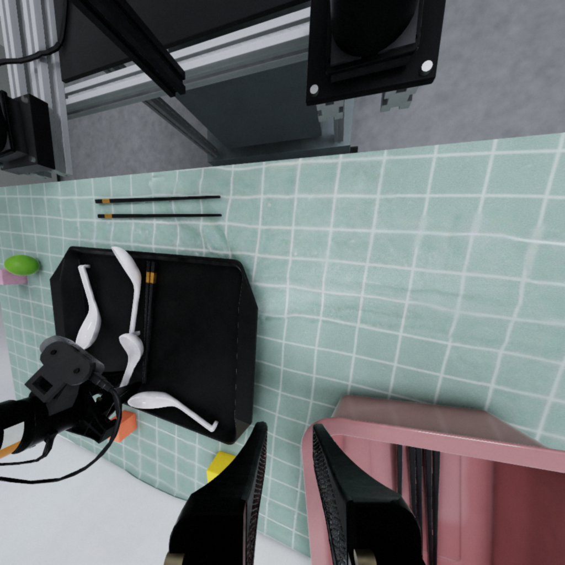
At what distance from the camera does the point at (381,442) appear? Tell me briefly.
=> Depth: 23.7 centimetres.
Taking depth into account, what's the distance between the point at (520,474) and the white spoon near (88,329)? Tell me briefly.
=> roughly 63.4 centimetres
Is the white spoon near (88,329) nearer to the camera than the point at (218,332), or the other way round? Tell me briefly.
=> The point at (218,332) is closer to the camera.
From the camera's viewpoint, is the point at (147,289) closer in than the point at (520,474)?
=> No.
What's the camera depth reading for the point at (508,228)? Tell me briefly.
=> It's about 18.1 centimetres away.
